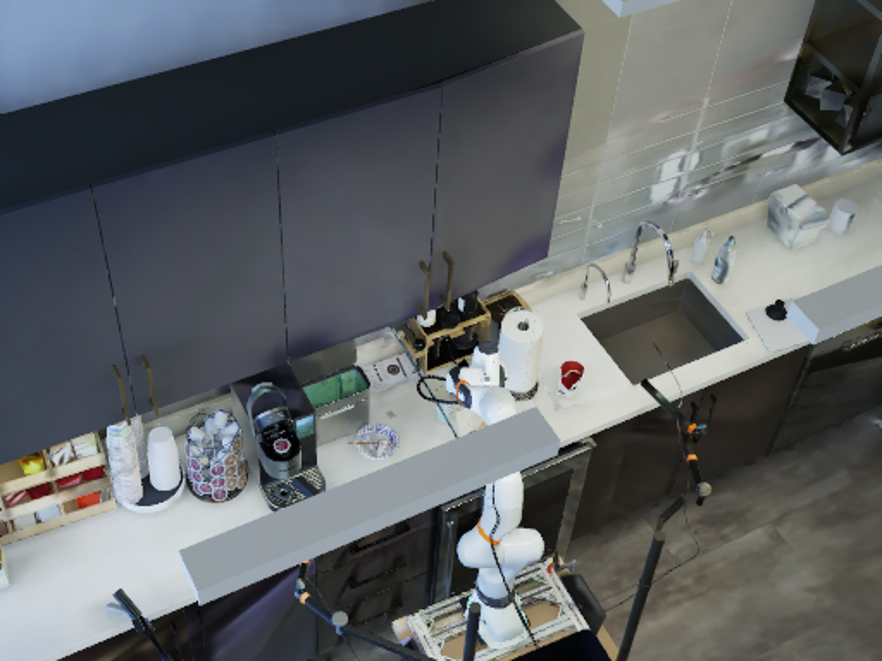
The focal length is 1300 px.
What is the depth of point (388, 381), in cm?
461.3
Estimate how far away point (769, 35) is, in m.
4.487
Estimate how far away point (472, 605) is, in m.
3.317
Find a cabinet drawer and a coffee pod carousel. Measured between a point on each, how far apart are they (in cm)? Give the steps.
Cabinet drawer: at (357, 574), depth ~ 445.5 cm
Coffee pod carousel: at (202, 438), depth ~ 417.7 cm
Gap across the image ~ 68.5 cm
Depth gap = 445.5 - 417.7 = 27.8 cm
Total distance = sqrt(gap across the image**2 + depth gap**2) = sqrt(68.5**2 + 27.8**2) = 73.9 cm
